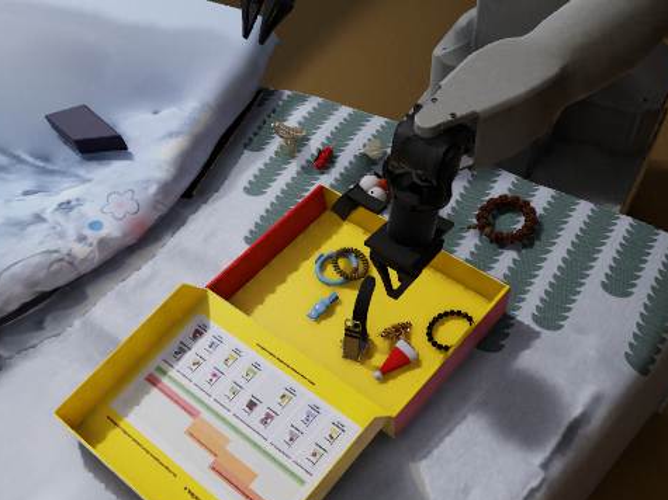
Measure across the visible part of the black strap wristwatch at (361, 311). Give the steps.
Physical size: about 11.9 cm
Edges: (352, 359), (368, 275)
Size in pixels = sqrt((368 - 352)^2 + (359 - 275)^2) = 86 px
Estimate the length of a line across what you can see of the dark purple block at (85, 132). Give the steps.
Physical size: about 6.5 cm
Edges: (73, 147), (99, 117)
Size in pixels = sqrt((99 - 73)^2 + (147 - 117)^2) = 40 px
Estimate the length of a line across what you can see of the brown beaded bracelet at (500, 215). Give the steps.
Physical size: about 9.4 cm
Edges: (481, 205), (532, 233)
Size in pixels = sqrt((532 - 481)^2 + (233 - 205)^2) = 58 px
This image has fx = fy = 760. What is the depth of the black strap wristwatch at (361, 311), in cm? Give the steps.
Depth = focal length * physical size / size in pixels = 760 * 11.9 / 86 = 105.2 cm
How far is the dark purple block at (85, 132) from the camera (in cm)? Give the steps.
Depth = focal length * physical size / size in pixels = 760 * 6.5 / 40 = 123.5 cm
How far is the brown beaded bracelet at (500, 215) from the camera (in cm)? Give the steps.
Depth = focal length * physical size / size in pixels = 760 * 9.4 / 58 = 123.2 cm
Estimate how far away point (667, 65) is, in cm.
154.2
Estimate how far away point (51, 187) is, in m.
1.232
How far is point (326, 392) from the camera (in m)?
0.969
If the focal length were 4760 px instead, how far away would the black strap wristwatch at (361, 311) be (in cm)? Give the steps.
Depth = focal length * physical size / size in pixels = 4760 * 11.9 / 86 = 658.7 cm
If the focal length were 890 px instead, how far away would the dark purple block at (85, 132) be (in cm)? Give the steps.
Depth = focal length * physical size / size in pixels = 890 * 6.5 / 40 = 144.6 cm
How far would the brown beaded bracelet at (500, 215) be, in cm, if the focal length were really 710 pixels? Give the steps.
Depth = focal length * physical size / size in pixels = 710 * 9.4 / 58 = 115.1 cm
